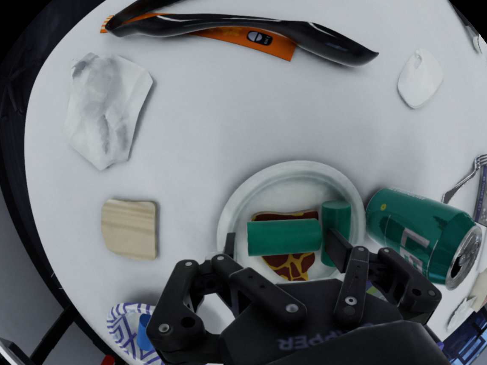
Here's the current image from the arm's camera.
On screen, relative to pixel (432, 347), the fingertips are higher.
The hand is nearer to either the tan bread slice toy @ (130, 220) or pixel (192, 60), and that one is the tan bread slice toy @ (130, 220).
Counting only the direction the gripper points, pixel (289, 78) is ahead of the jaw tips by 3.1 cm.
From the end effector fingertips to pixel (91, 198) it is 20.7 cm.
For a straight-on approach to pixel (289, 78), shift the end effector 1.2 cm right and 14.1 cm up.
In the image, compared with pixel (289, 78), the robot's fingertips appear lower.
